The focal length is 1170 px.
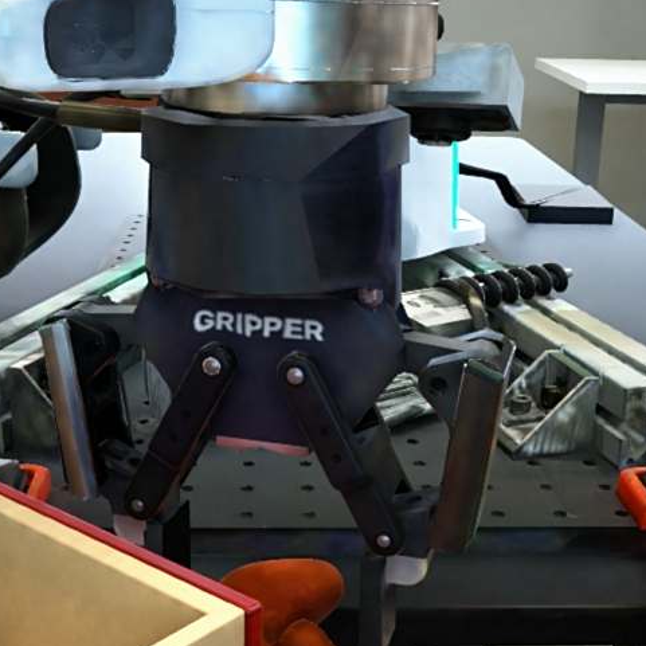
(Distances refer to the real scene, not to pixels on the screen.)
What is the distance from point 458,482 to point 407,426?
23.0 centimetres

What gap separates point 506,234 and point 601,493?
550 millimetres

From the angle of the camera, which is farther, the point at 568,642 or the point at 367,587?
the point at 568,642

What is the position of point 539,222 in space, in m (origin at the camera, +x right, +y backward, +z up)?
(0.196, -1.064, 0.091)

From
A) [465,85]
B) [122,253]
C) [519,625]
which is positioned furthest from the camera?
[122,253]

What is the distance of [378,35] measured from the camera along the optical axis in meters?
0.29

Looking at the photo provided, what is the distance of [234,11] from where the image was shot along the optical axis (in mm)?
277

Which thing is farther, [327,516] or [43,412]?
[43,412]

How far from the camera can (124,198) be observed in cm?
114.9

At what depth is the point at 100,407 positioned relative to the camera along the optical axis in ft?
1.21

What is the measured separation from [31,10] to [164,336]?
0.12m

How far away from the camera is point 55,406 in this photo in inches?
14.23

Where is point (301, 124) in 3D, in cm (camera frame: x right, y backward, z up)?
(-0.6, -30.2, 5.1)

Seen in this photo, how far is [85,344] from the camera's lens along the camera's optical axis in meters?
0.35

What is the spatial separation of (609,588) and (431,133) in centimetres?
18.5

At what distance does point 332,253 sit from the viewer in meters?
0.31

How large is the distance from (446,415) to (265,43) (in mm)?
115

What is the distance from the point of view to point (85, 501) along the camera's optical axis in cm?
47.7

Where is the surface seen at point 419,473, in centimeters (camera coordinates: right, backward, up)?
(4.2, -50.9, -6.6)

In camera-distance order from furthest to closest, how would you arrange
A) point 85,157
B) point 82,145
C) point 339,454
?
1. point 85,157
2. point 82,145
3. point 339,454

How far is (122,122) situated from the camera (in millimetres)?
341

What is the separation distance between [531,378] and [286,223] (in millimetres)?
281

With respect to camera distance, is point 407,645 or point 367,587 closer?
point 367,587
